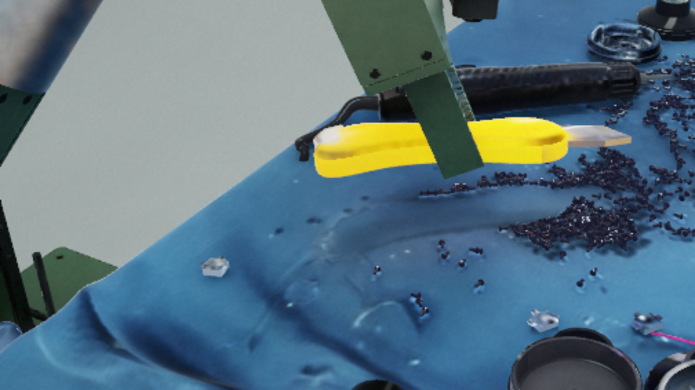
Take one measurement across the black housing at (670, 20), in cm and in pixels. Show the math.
True size ≈ 3.3 cm
Endpoints: (669, 41), (672, 3)
Size in pixels = sqrt((672 - 669)^2 + (41 - 3)^2) = 38 px
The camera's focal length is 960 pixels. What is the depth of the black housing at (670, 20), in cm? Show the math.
Distance from the camera = focal length * true size / size in pixels = 960 * 3.3 / 38 = 83.4 cm
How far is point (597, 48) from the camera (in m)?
0.799
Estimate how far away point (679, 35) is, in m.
0.835
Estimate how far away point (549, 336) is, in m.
0.489
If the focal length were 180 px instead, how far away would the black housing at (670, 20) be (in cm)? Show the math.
Distance from the camera = focal length * true size / size in pixels = 180 * 3.3 / 38 = 15.6 cm
